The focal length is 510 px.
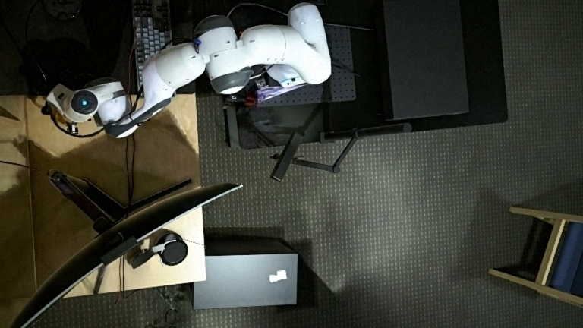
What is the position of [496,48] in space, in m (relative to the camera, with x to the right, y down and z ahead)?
(0.921, -0.518, 2.295)

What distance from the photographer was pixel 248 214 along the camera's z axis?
2741mm

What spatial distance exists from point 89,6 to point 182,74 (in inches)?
26.73

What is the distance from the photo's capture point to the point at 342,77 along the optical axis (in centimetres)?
208.0

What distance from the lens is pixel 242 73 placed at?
1.396m

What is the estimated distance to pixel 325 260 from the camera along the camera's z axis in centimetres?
286.5

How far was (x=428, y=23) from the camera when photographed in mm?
2100

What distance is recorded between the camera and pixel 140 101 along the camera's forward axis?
72.73 inches

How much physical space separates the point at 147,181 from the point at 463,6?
1539 millimetres

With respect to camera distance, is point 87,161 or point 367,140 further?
point 367,140

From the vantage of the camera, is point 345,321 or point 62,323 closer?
point 62,323

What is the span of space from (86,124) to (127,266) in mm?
530

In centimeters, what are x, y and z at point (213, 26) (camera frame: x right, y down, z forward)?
(-21.0, -37.2, 137.8)

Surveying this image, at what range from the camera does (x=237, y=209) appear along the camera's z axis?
8.937 feet

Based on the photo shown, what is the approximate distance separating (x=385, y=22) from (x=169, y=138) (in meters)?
0.966

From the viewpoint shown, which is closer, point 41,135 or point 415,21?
point 41,135

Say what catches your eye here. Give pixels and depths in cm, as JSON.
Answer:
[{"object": "dark grey box", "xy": [436, 42], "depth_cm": 211.1}, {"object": "headphones", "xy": [165, 244], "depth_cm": 176.8}, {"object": "black monitor", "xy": [155, 214], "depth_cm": 137.7}]

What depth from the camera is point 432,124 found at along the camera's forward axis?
2210 millimetres
